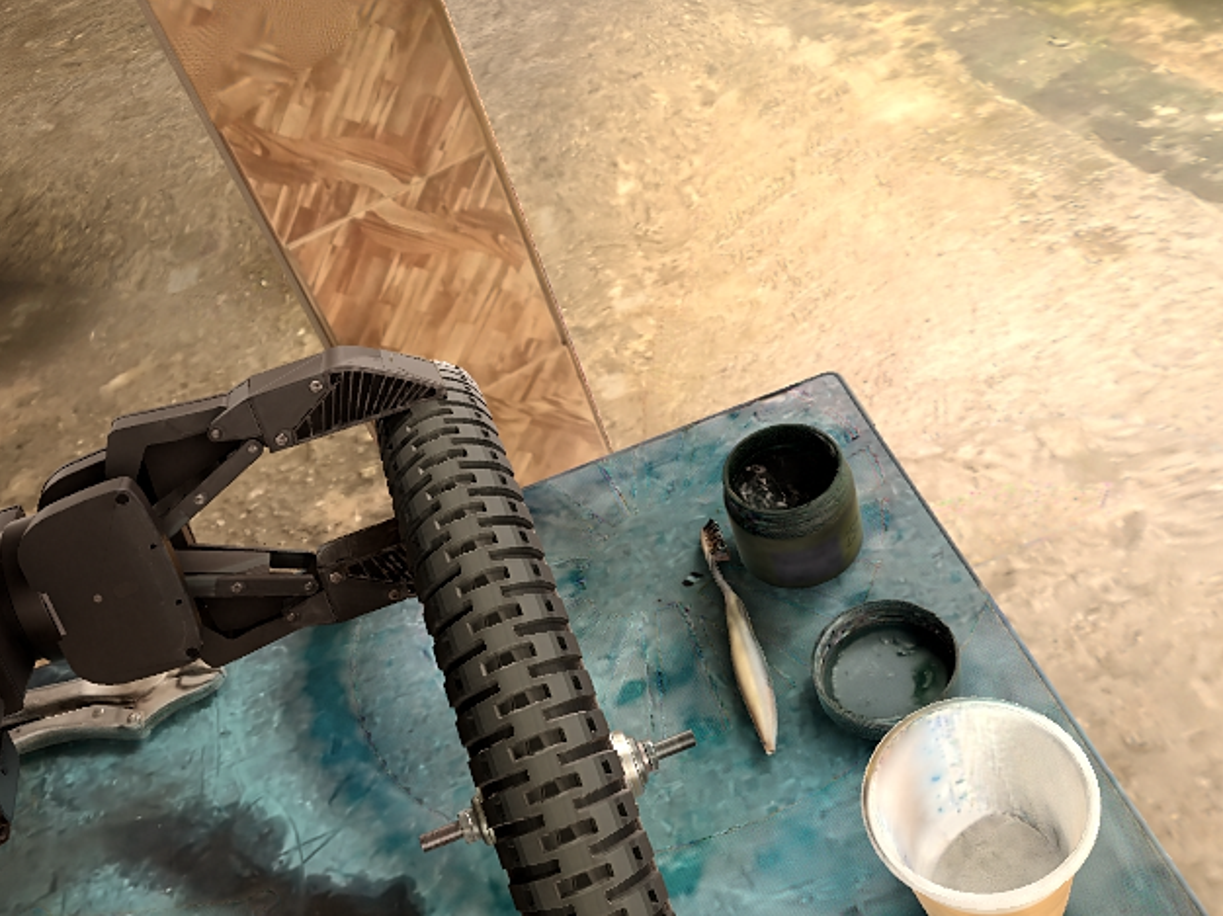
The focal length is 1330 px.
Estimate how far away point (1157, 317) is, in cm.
200.6
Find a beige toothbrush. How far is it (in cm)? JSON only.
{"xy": [762, 715], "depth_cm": 82.6}
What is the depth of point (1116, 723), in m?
1.513
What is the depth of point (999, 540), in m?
1.758
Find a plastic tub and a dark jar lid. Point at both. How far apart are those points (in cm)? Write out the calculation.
Plastic tub: at (1007, 801), depth ≈ 74.5 cm
Dark jar lid: at (878, 647), depth ≈ 85.5 cm
Gap in the image plane ≈ 8.0 cm
Depth gap = 85.5 - 74.5 = 11.0 cm
Total distance = √(gap in the image plane² + depth gap²) = √(8.0² + 11.0²) = 13.6 cm
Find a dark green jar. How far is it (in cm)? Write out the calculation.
Location: (813, 495)
Opposite edges: (770, 425), (815, 585)
Size in pixels = √((815 - 770)² + (585 - 425)²) = 166 px
Actual size ≈ 11.2 cm
Depth = focal length × actual size / size in pixels = 1330 × 11.2 / 166 = 89.7 cm
